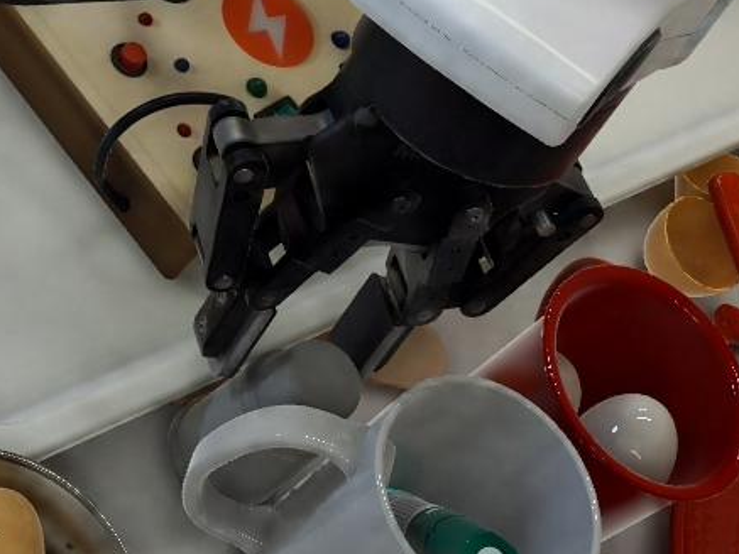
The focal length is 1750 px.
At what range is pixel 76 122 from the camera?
62.6 centimetres

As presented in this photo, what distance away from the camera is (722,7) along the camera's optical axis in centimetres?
45.7

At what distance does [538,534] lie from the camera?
0.59 metres

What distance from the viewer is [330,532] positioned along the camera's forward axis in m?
0.55

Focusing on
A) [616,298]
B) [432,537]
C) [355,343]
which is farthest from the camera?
[616,298]

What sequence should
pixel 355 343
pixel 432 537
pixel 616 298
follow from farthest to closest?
pixel 616 298, pixel 355 343, pixel 432 537

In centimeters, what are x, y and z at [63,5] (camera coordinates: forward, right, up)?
(63.1, -11.2, 9.9)

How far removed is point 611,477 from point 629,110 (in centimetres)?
26.1

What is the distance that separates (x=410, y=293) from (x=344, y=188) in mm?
65

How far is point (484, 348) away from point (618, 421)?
0.08m

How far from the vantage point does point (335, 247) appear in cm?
52.3

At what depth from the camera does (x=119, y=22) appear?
642 mm

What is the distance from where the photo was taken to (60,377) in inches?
23.34

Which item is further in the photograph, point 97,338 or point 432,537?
point 97,338

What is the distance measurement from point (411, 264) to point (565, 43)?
0.17 metres

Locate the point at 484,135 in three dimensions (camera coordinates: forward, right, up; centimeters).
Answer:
(47.4, 3.1, 3.8)

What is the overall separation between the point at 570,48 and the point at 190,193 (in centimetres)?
24.5

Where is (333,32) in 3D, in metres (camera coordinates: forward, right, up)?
(0.700, -0.014, 0.098)

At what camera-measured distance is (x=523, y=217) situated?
0.56m

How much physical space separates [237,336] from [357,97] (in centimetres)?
10.4

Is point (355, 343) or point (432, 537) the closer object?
point (432, 537)

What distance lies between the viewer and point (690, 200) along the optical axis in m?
0.78
